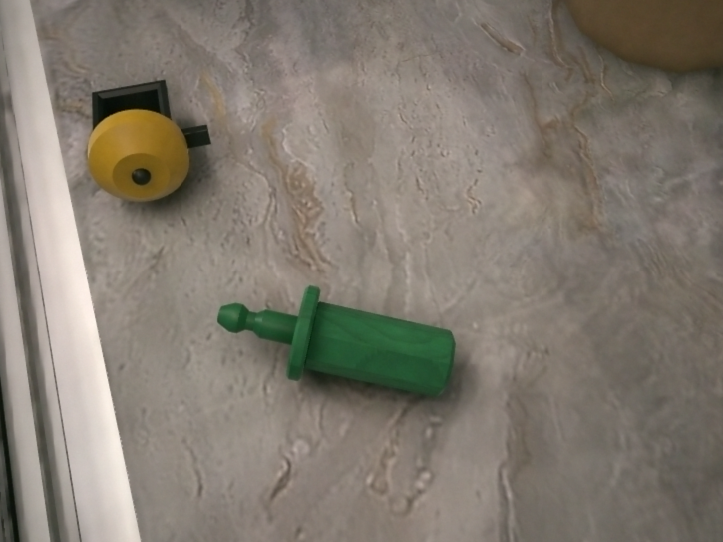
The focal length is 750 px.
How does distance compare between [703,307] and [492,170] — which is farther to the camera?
[492,170]

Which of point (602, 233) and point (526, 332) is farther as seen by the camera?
point (602, 233)

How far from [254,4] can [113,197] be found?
120 mm

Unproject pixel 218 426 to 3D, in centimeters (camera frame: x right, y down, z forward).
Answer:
(-4.8, 5.2, 25.1)

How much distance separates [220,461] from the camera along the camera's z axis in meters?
0.245

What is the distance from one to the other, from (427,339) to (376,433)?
37 mm

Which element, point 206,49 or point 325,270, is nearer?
point 325,270

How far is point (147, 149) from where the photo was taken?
0.268m

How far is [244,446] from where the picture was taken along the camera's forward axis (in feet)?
0.813

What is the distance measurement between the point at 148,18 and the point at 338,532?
0.795 feet

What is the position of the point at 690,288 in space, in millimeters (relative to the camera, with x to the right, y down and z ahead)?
(123, 7, 281)

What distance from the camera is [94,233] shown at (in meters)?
0.287

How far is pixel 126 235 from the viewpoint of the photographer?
0.287m

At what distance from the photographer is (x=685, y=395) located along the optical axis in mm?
260

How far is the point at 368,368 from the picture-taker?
0.242 metres

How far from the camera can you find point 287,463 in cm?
24.5

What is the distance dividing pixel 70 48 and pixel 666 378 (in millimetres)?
281

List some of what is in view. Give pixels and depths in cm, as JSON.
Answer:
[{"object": "bell", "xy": [145, 124], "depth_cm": 26.8}, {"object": "grip", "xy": [376, 362], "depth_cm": 24.1}]
